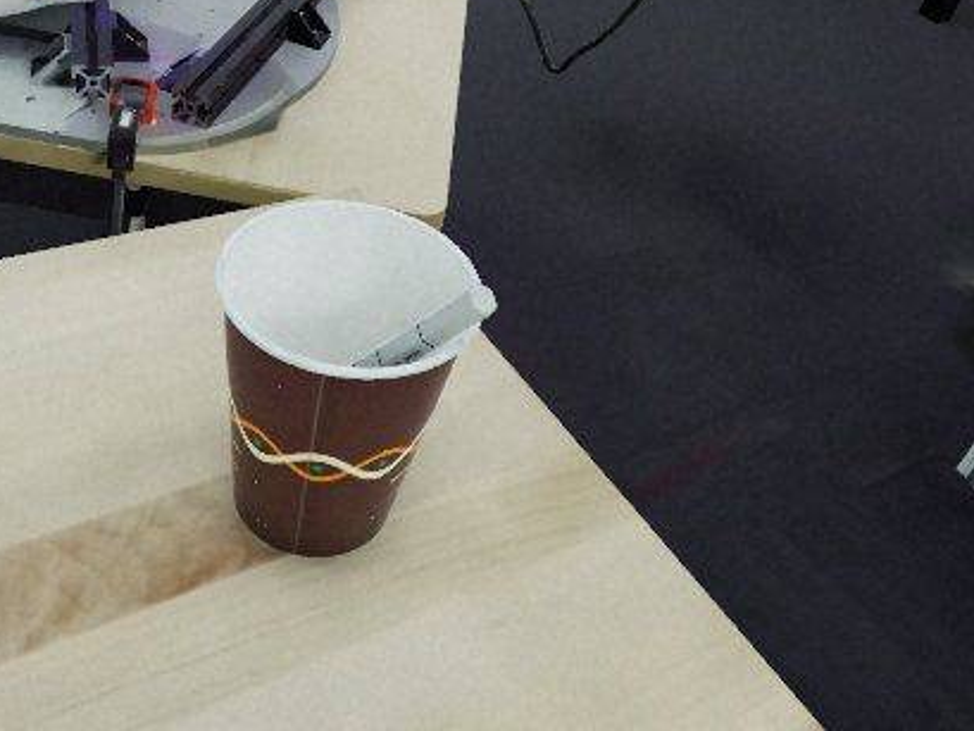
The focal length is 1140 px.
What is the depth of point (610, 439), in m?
1.732
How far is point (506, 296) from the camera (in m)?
1.956
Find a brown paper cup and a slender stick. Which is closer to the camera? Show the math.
Brown paper cup: pixel (289, 313), depth ≈ 41.9 cm
Slender stick: pixel (401, 344), depth ≈ 36.4 cm
Comparison: 36.4 < 41.9
Closer: slender stick
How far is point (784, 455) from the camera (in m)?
1.775
